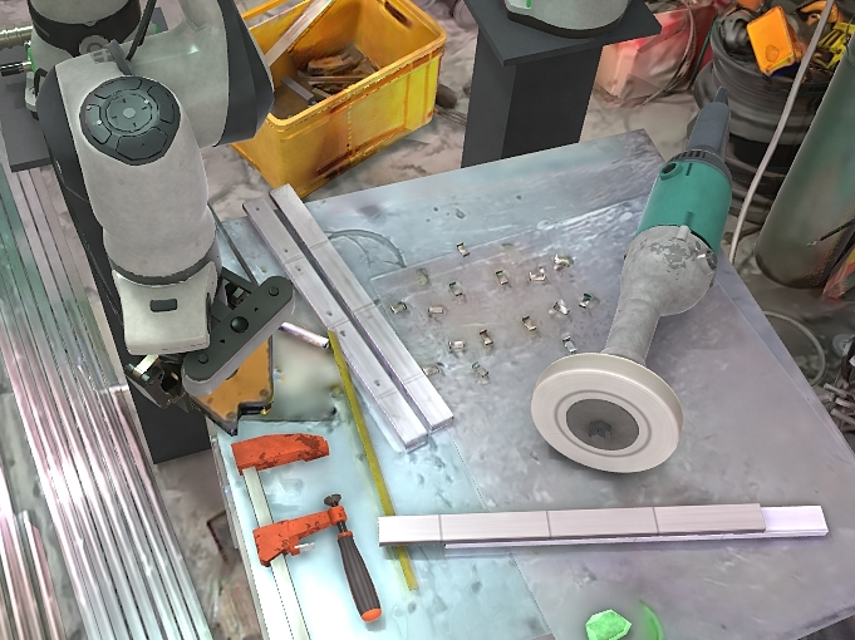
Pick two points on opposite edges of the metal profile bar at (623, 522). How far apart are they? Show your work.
Actual size ~ 35.4 cm
Edge pixels: (378, 531), (763, 518)
Size in pixels = sqrt((763 - 378)**2 + (531 - 518)**2) = 385 px
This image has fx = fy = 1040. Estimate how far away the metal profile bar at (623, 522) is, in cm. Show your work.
Depth = focal length * actual size / size in pixels = 1040 * 35.4 / 385 = 95.6 cm
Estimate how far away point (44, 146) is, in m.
1.218
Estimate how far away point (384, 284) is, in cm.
112.4
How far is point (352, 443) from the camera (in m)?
1.012
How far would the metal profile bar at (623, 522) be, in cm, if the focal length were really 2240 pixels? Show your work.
Depth = focal length * actual size / size in pixels = 2240 * 35.4 / 385 = 206.0 cm
